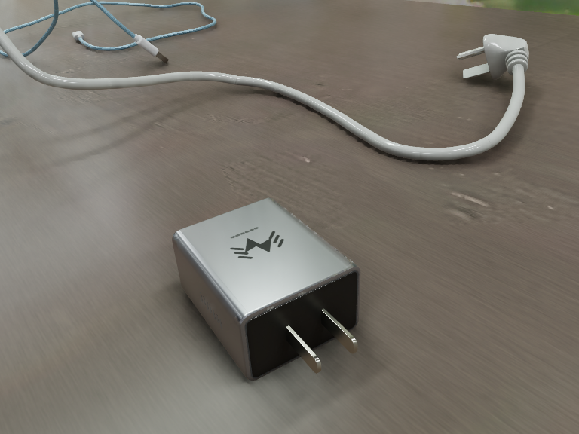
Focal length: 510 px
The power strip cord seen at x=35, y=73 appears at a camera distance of 28cm.
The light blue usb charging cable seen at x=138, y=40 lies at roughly 43cm from the camera.
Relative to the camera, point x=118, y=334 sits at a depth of 17cm.
